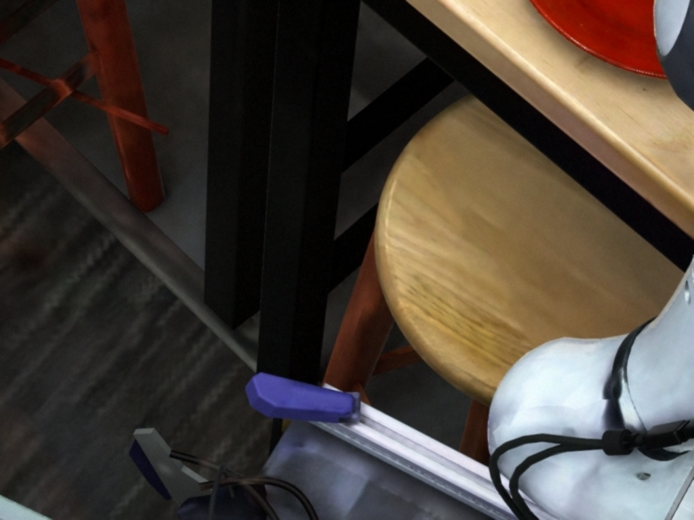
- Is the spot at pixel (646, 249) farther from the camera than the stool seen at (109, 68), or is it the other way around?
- That's the stool seen at (109, 68).
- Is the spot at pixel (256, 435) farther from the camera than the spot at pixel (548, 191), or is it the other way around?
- That's the spot at pixel (256, 435).
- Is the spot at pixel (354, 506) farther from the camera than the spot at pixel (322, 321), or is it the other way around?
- That's the spot at pixel (322, 321).
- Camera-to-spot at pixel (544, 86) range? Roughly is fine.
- Roughly 1.8 m.
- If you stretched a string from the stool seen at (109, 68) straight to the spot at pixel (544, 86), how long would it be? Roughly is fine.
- About 0.8 m.
